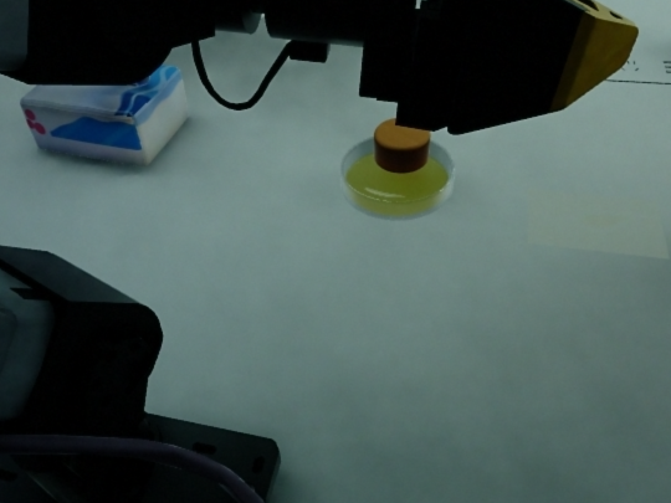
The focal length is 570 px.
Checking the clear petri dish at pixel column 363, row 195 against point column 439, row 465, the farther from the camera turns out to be the clear petri dish at pixel column 363, row 195.
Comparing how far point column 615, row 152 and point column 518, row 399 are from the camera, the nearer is point column 518, row 399.
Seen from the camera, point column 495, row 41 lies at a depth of 8 in.
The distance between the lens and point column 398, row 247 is 19 in.
